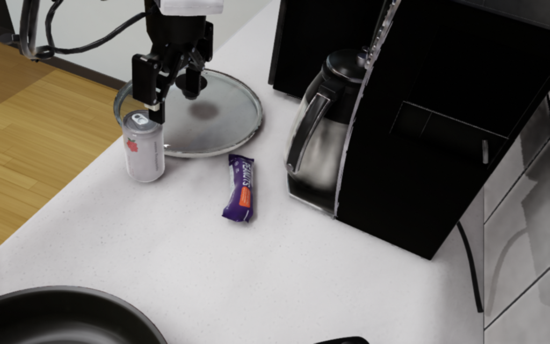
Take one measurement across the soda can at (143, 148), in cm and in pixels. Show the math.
True span ≈ 11.2 cm
Endpoints: (140, 109), (147, 182)
Span in pixels = √((147 - 140)² + (182 - 109)²) = 73 px
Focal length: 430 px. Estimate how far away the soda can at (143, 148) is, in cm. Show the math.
Distance = focal length × true span / span in pixels = 430 × 11.2 / 73 = 66.0 cm
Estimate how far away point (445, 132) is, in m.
0.52
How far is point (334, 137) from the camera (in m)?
0.62
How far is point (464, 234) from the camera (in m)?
0.68
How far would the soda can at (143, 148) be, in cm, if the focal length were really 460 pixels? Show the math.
Distance = focal length × true span / span in pixels = 460 × 11.2 / 73 = 70.6 cm
